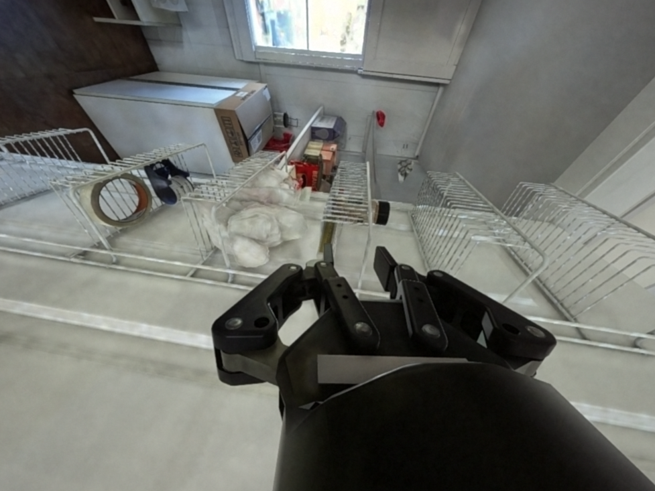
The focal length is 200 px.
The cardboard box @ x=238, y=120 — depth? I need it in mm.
In camera coordinates, the cardboard box @ x=238, y=120 has a depth of 968 mm.

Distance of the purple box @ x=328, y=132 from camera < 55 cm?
No

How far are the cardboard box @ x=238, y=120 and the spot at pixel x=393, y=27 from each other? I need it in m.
The segment joining the cardboard box @ x=238, y=120 and the spot at pixel x=393, y=27 has a length of 0.985 m.

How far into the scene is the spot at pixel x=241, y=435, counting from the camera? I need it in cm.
The spot at pixel x=241, y=435 appears at a camera distance of 18.5 cm.

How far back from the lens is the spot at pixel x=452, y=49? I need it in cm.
Relative to the camera, the spot at pixel x=452, y=49 sits at a depth of 105.1 cm.

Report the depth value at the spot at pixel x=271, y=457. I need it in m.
The camera sees the spot at pixel x=271, y=457 at a depth of 0.175 m.

